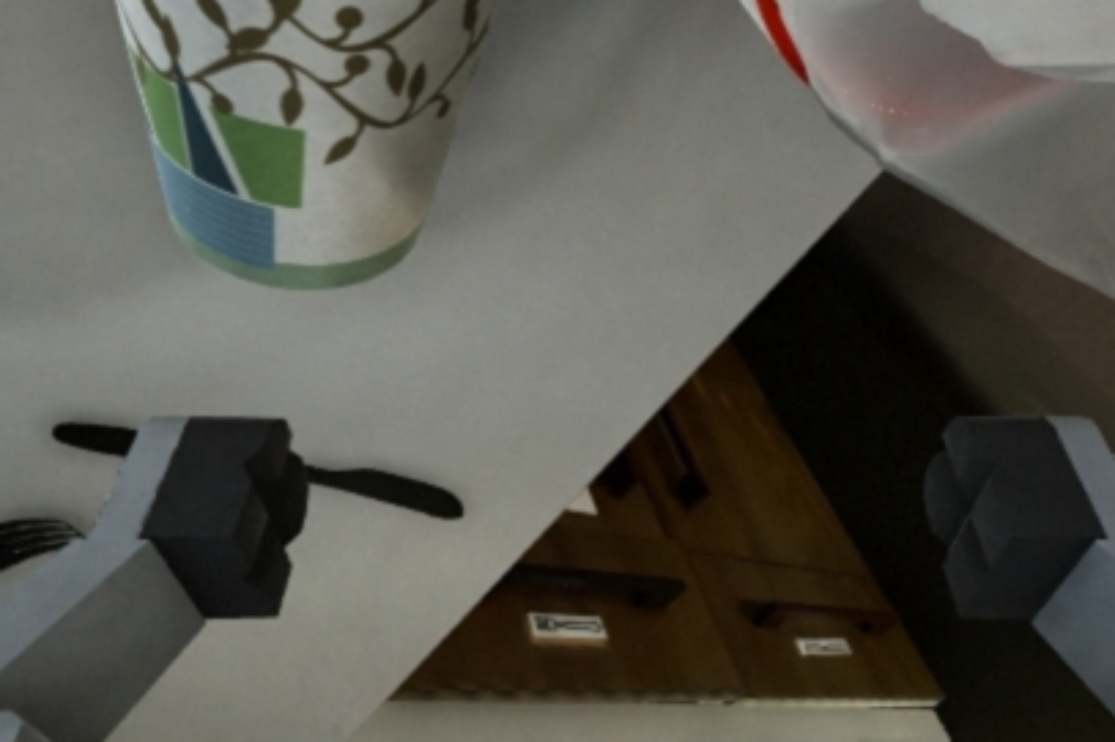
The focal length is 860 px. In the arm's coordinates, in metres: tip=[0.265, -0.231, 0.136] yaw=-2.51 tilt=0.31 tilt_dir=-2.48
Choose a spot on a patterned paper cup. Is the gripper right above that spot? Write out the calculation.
Patterned paper cup: pixel (343, 39)
Going straight down, the gripper lands at: (462, 73)
Gap right in the image ≈ -0.021 m
Gap up in the image ≈ 0.018 m
Image right, in the arm's axes = (cos(yaw), sin(yaw)) = (cos(-2.51), sin(-2.51)) = (-0.807, -0.590)
Image up, in the arm's axes = (-sin(yaw), cos(yaw)) = (0.590, -0.807)
Move = gap right * image right + gap up * image up = -0.021 * (-0.807, -0.590) + 0.018 * (0.590, -0.807) = (0.028, -0.002) m
Goal = tip + move = (0.265, -0.231) + (0.028, -0.002) = (0.293, -0.233) m
Distance to move = sqrt(0.028^2 + (-0.002)^2) = 0.028 m
Lined up (within 0.02 m)? 0.028 >= 0.02, so no
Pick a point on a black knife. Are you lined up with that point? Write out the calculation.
Black knife: pixel (409, 491)
Going straight down, the gripper lands at: (462, 73)
Gap right in the image ≈ -0.032 m
Gap up in the image ≈ -0.210 m
Image right, in the arm's axes = (cos(yaw), sin(yaw)) = (cos(-2.51), sin(-2.51)) = (-0.807, -0.590)
Image up, in the arm's axes = (-sin(yaw), cos(yaw)) = (0.590, -0.807)
Move = gap right * image right + gap up * image up = -0.032 * (-0.807, -0.590) + (-0.210) * (0.590, -0.807) = (-0.098, 0.188) m
Goal = tip + move = (0.265, -0.231) + (-0.098, 0.188) = (0.167, -0.043) m
Distance to move = sqrt((-0.098)^2 + 0.188^2) = 0.212 m
Lined up (within 0.02 m)? 0.212 >= 0.02, so no
